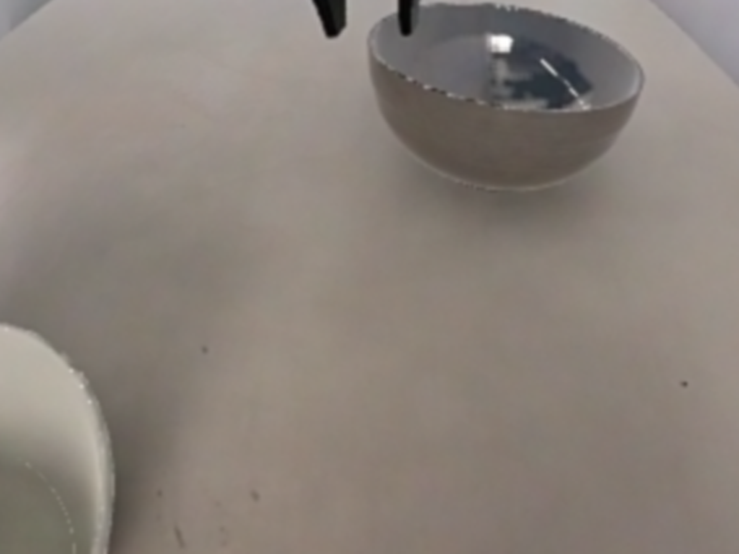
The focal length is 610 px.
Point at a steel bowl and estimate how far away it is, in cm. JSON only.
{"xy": [500, 123], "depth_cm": 24.5}
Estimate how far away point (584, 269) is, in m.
0.28
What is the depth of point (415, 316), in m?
0.25
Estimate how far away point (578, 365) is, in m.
0.24
